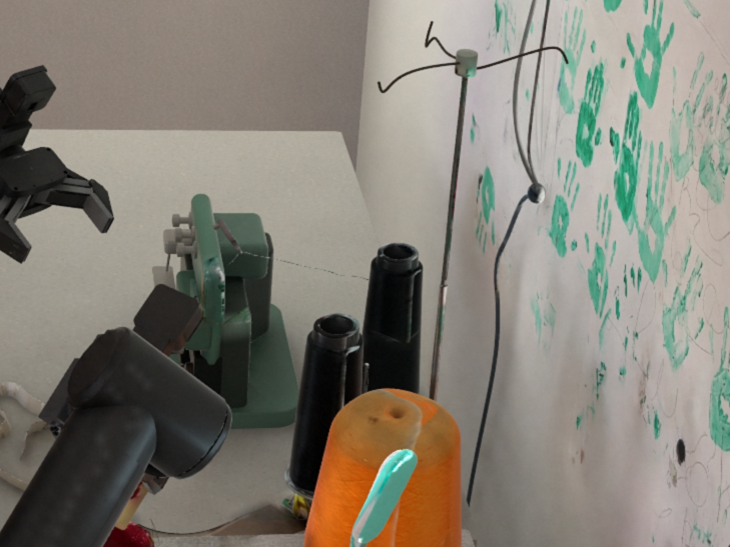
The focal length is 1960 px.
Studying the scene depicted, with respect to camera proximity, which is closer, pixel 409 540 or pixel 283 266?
pixel 409 540

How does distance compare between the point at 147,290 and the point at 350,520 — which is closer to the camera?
the point at 350,520

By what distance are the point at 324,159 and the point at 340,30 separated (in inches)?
30.28

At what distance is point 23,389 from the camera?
2.232m

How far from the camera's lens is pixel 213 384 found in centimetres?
219.4

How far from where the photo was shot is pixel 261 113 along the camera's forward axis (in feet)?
11.978

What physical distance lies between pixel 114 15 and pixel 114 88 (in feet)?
0.466

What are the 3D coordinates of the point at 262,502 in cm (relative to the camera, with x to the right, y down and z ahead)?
(-11.0, 24.6, 209.8)

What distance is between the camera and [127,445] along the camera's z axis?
5.049 feet

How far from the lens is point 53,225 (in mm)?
2628

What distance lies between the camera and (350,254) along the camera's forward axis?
2619 mm

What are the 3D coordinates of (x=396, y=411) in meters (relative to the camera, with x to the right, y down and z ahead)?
(0.030, 0.134, 1.902)

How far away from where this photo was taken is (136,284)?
2.502 m

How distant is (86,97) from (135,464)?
2.119 m

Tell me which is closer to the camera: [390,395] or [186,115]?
[390,395]

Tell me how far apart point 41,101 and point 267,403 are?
1.409 feet

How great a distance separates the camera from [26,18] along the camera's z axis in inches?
137.53

